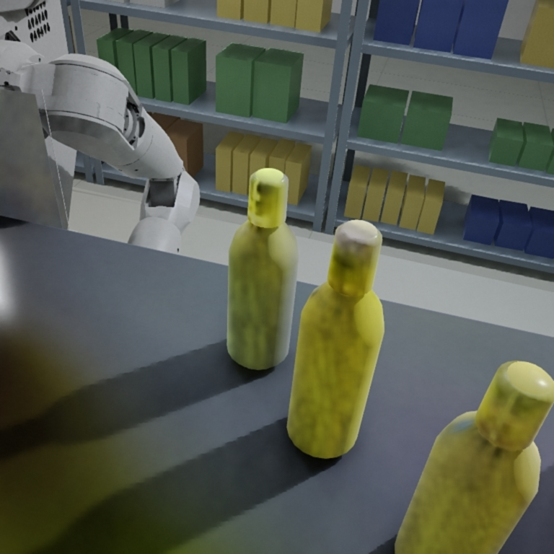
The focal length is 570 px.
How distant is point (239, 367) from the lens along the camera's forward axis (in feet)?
1.09

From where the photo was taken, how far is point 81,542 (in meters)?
0.25

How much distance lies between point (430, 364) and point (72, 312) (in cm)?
22.3

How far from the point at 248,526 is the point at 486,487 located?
11.7 centimetres

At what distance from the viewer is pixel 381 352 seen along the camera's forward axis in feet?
1.15

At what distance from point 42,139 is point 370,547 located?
0.33 metres

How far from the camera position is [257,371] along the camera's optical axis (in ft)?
1.09

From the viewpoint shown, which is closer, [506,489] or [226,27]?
[506,489]

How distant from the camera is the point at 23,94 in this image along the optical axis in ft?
1.24

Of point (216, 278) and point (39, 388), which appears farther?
point (216, 278)

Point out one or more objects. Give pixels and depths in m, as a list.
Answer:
- yellow bottle [273, 257]: 0.280 m

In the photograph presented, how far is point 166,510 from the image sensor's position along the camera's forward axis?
0.26 m

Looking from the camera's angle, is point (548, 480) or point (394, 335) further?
point (394, 335)

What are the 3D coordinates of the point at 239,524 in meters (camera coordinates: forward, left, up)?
(0.259, 0.017, -0.112)

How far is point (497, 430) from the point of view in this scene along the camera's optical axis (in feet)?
0.59

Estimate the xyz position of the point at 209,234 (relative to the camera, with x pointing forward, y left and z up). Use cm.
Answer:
(256.7, 30.3, 19.3)

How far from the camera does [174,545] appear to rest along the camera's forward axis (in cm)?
24.9

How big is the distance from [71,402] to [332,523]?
0.15 meters
